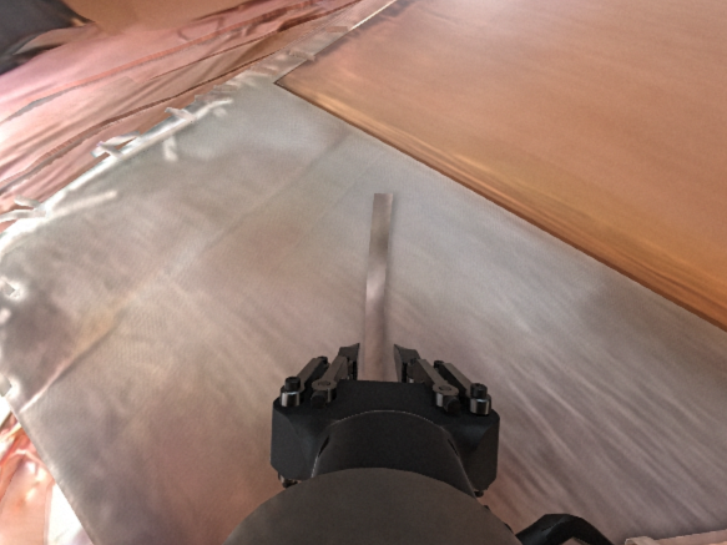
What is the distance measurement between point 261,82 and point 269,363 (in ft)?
1.207

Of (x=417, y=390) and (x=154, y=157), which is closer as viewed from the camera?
(x=417, y=390)

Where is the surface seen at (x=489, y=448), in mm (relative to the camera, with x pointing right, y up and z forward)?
(48, -66, 109)

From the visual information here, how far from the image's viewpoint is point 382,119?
1.124 feet

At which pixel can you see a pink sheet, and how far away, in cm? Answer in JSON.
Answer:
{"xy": [41, 71], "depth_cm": 100.5}

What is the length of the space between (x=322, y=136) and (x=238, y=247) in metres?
0.166

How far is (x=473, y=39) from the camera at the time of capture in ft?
1.358

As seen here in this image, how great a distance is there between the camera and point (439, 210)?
0.960 ft

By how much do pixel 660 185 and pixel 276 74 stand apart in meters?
0.484

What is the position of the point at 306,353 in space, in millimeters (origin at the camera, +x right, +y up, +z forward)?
(-50, -70, 248)

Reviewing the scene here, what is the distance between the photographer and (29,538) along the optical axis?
2.726 ft

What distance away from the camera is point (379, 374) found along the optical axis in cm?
23.8

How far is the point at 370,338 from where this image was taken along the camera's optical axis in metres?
0.248

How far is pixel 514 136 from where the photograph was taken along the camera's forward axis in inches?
12.87

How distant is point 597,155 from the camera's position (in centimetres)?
31.4

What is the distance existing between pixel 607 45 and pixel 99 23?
1772 millimetres

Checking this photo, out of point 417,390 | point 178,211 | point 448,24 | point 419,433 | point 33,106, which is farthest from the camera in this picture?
point 33,106

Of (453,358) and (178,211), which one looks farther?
(178,211)
